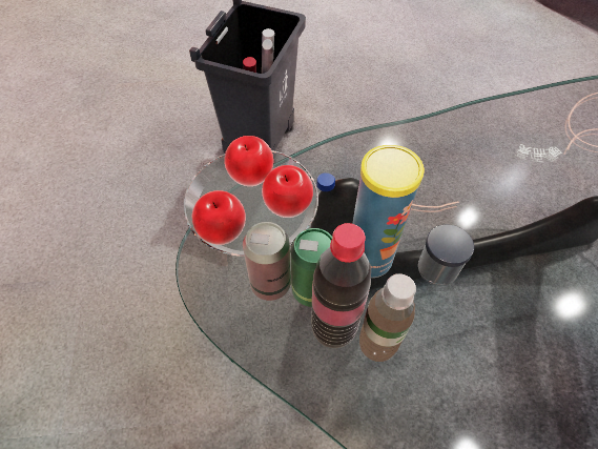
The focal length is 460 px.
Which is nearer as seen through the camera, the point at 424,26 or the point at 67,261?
the point at 67,261

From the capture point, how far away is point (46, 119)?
1402mm

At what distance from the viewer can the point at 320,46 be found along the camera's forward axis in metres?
1.58

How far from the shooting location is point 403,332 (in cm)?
50.7

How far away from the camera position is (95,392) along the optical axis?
946 mm

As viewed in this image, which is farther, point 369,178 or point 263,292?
point 263,292

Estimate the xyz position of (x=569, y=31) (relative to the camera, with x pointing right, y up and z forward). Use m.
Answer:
(0.920, 0.659, 1.614)

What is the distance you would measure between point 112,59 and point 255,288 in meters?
1.28

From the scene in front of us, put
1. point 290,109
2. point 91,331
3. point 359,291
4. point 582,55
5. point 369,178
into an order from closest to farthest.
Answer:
point 359,291 → point 369,178 → point 91,331 → point 290,109 → point 582,55

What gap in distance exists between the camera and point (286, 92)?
1195mm

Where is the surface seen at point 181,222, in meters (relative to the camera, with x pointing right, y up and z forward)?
(-0.303, 0.005, 1.184)

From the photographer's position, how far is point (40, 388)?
951 millimetres

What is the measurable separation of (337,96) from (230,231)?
36.50 inches

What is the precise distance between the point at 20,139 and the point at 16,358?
68.9cm

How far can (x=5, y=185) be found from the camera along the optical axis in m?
1.26

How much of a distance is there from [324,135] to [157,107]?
526 mm

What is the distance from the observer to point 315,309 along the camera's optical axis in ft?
1.74
